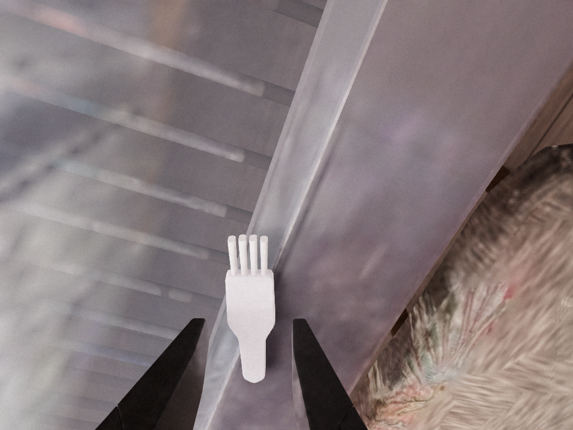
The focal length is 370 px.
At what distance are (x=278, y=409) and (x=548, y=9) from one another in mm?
155

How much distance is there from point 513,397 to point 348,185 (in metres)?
0.276

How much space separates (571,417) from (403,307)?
280 millimetres

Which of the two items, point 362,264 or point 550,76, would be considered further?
point 362,264

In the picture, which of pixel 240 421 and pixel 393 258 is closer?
pixel 393 258

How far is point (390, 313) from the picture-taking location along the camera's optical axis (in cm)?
12.5

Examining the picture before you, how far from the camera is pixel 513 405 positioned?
0.284m

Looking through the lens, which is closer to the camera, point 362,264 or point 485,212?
point 362,264

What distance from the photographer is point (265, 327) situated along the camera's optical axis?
0.400 feet

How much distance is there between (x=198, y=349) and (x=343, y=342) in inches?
2.11

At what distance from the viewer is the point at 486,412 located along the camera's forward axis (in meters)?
0.287

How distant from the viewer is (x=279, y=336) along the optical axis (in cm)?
13.1

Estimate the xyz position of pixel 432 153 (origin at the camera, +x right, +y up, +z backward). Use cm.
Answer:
(3.8, 1.6, -9.7)

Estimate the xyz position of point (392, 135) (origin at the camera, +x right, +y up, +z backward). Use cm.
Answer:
(2.7, 2.0, -9.5)

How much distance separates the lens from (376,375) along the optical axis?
31.7 centimetres

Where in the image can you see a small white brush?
(248, 288)

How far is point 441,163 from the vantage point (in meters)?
0.098

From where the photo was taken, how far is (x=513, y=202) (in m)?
0.223
